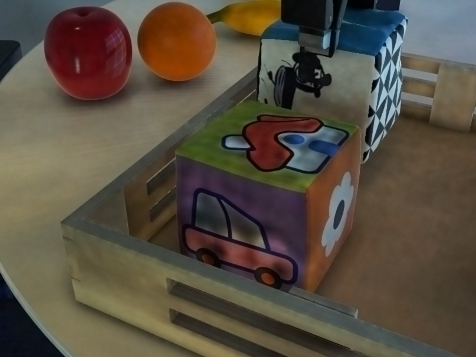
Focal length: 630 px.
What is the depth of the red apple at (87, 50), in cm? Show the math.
Actual size ≈ 7.9 cm
Edge pixels: (87, 6), (87, 99)
Apparent size = 99 - 6 = 93 px
Distance = focal length · actual size / apparent size = 630 · 7.9 / 93 = 53.5 cm
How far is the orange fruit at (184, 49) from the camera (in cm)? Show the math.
Actual size ≈ 7.0 cm
Edge pixels: (148, 13), (205, 69)
Apparent size = √((205 - 148)² + (69 - 13)²) = 80 px
Distance = focal length · actual size / apparent size = 630 · 7.0 / 80 = 55.1 cm
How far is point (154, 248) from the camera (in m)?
0.302
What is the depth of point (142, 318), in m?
0.327
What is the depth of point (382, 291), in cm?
34.6
